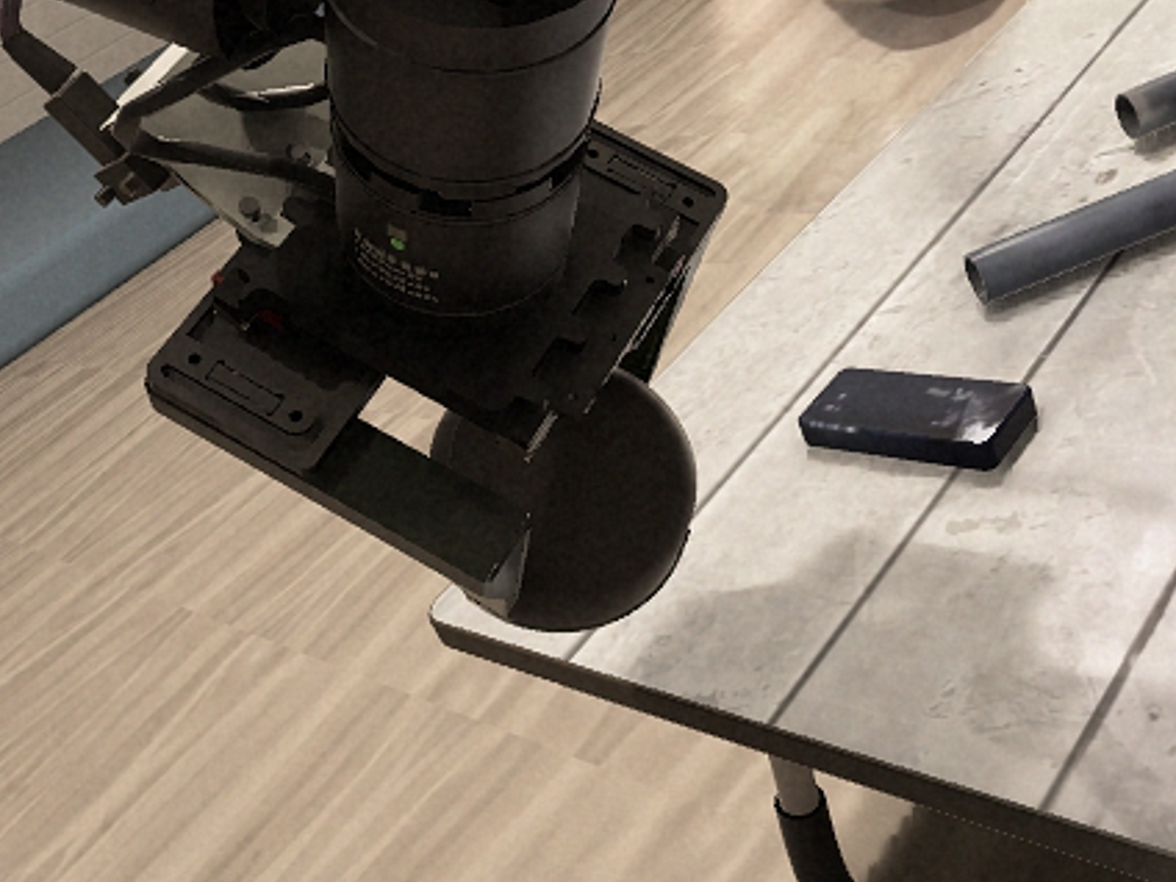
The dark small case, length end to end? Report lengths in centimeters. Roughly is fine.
9 centimeters

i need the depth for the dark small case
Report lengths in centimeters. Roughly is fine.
55 centimeters

